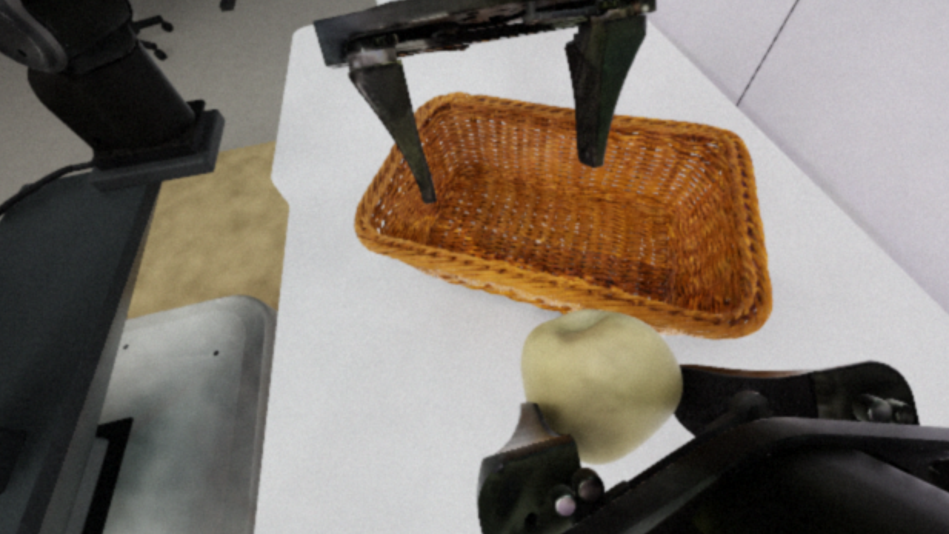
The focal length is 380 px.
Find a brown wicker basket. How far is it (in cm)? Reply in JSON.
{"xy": [719, 262], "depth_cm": 27.1}
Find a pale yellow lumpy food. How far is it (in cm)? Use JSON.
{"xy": [583, 360], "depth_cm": 12.7}
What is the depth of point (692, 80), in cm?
52.0
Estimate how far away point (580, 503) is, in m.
0.07
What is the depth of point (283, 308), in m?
0.35
